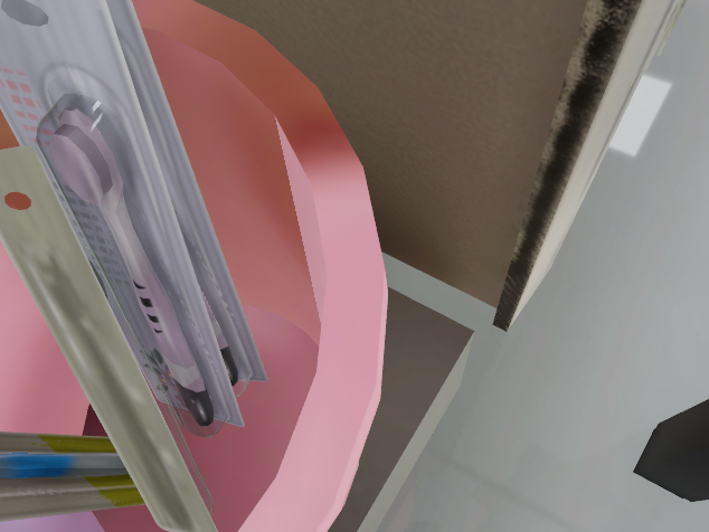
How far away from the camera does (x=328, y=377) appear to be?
0.130 m

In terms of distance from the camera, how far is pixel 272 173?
0.200 m

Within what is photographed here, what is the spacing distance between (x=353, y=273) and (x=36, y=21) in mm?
128

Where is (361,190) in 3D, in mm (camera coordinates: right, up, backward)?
(2, 17, -151)

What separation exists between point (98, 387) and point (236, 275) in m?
0.095

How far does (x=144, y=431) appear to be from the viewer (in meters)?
0.255

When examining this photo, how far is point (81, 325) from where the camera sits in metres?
0.238

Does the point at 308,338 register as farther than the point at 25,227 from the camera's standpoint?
Yes

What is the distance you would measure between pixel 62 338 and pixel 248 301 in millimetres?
116

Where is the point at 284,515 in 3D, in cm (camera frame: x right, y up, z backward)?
(-1.5, -5.4, -11.7)

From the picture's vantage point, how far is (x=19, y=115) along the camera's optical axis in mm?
197

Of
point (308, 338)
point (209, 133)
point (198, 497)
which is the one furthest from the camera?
point (308, 338)

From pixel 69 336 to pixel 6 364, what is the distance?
0.192 ft

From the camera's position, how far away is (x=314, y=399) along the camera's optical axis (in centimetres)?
12.8

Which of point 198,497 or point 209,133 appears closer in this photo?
point 209,133

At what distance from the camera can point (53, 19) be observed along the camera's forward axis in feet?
0.547

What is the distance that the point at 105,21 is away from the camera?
162 millimetres
